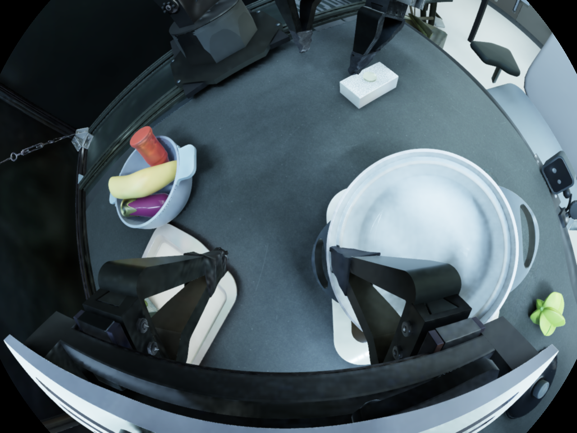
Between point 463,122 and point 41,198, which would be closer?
point 463,122

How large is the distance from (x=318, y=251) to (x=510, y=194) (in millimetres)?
131

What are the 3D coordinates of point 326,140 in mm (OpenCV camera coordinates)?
(43, -86, 238)

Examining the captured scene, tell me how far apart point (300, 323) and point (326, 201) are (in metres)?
0.126

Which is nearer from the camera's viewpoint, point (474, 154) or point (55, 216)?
point (474, 154)

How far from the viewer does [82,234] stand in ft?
0.997

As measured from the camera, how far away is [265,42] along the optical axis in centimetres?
26.4

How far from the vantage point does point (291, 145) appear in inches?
9.69

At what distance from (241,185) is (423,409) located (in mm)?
252

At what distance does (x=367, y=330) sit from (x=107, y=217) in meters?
0.423

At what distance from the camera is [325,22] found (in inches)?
11.25

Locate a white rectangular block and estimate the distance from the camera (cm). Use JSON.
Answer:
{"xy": [382, 82], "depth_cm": 21.5}

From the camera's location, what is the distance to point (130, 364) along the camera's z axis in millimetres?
34

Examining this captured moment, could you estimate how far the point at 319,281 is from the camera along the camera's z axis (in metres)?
0.148

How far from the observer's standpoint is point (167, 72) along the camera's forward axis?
35.6 cm

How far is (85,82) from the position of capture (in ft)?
0.940

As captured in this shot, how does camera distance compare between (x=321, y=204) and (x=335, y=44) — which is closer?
(x=321, y=204)

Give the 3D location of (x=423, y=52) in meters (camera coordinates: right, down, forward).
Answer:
(0.213, -0.258, 0.235)
